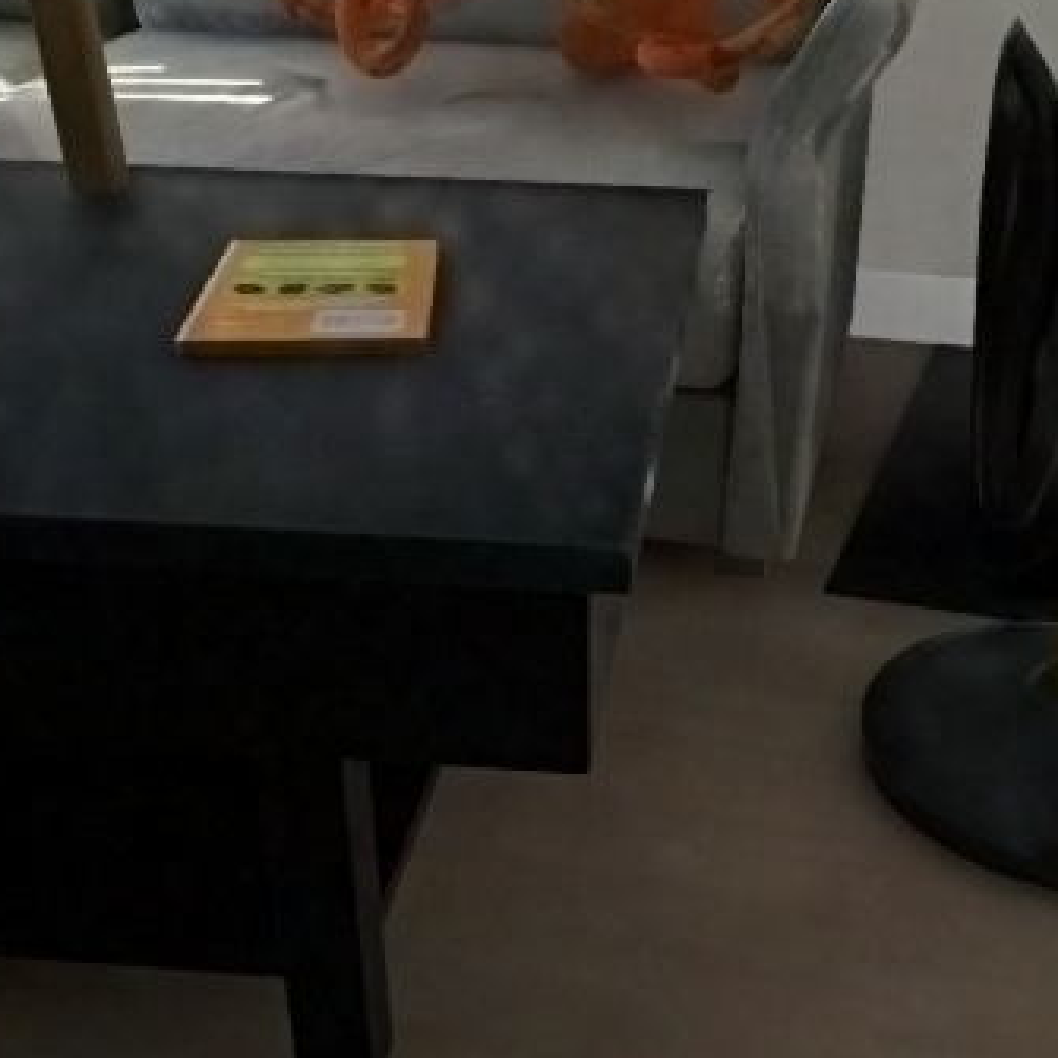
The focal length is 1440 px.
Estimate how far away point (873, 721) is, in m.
1.141
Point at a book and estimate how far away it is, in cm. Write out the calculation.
Pixel: (314, 317)
Opposite edges: (199, 298), (432, 295)
Size in the image = √((432 - 199)² + (298 - 295)²) = 233 px
Real size ≈ 13.2 cm
Distance from the camera = focal length · real size / size in the image = 1440 · 13.2 / 233 = 81.6 cm
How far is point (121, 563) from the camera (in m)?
0.605
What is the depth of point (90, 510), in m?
0.603
